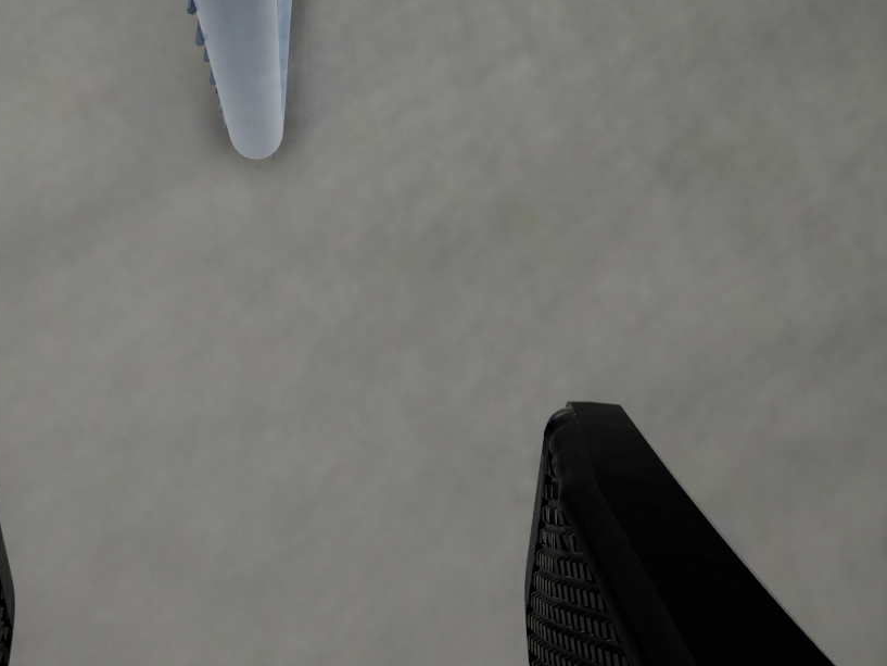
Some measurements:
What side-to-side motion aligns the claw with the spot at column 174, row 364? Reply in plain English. The horizontal offset in the image from the tool tip to the spot at column 174, row 364 is 0.020 metres left.
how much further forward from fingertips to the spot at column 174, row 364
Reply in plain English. Looking down the gripper's axis, the fingertips are behind the spot at column 174, row 364 by 0.084 metres.
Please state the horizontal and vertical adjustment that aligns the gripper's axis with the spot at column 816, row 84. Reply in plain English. The in-plane displacement from the gripper axis to the spot at column 816, row 84 amounts to 0.085 metres right and 0.013 metres down.
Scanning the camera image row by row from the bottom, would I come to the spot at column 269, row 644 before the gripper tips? Yes.
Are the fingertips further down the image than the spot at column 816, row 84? Yes.
